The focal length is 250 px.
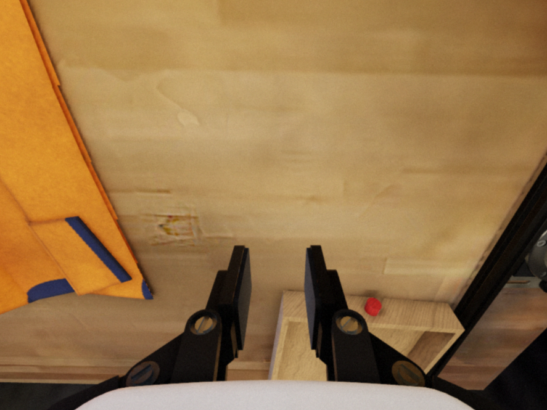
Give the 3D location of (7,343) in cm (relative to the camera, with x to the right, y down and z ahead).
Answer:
(-43.7, 22.9, 42.1)

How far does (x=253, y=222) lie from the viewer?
0.27 m

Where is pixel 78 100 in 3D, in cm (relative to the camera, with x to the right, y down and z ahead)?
(-16.2, -8.7, 21.3)

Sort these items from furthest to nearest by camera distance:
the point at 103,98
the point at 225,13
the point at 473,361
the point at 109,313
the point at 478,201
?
the point at 473,361
the point at 109,313
the point at 478,201
the point at 103,98
the point at 225,13

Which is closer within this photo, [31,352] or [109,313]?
[109,313]

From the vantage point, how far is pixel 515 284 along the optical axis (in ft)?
1.01

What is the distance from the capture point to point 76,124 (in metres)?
0.22

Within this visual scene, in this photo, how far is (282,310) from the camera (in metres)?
0.31

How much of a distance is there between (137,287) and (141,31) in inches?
11.03

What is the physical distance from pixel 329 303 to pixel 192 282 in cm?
27.7

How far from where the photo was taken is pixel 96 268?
0.984ft

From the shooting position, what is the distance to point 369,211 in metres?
0.26

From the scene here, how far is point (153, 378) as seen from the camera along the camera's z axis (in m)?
0.08

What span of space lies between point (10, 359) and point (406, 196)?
0.69m

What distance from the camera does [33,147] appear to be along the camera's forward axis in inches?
8.92

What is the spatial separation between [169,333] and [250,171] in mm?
311

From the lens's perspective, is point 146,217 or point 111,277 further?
point 111,277

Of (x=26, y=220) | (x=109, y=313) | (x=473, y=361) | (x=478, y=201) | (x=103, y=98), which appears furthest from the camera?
(x=473, y=361)

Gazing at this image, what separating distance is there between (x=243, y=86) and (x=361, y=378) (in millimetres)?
202

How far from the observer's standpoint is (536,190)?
9.21 inches

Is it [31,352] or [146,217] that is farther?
[31,352]

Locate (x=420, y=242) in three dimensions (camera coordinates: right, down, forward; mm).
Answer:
(170, 44, 281)

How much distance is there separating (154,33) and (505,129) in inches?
11.67
